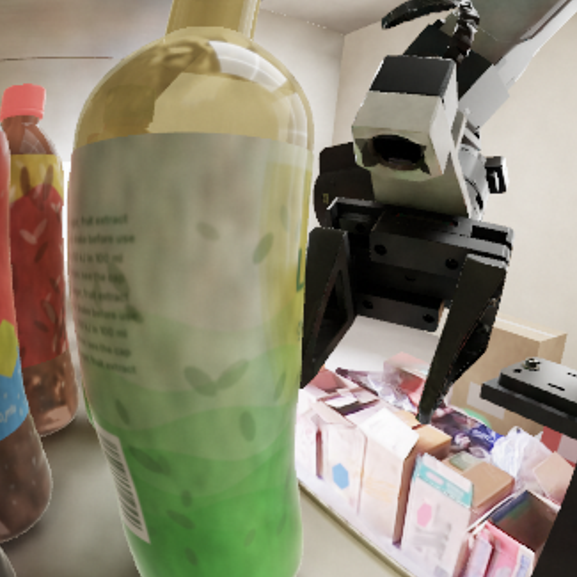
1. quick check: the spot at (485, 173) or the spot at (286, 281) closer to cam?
The spot at (286, 281).
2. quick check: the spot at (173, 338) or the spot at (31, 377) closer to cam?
The spot at (173, 338).
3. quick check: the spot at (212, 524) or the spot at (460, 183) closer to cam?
The spot at (212, 524).
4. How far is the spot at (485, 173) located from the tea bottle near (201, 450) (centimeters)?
25.4 centimetres.
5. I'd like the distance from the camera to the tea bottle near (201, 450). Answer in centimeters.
9.0 centimetres.
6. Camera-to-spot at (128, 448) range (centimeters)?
9.1 centimetres.
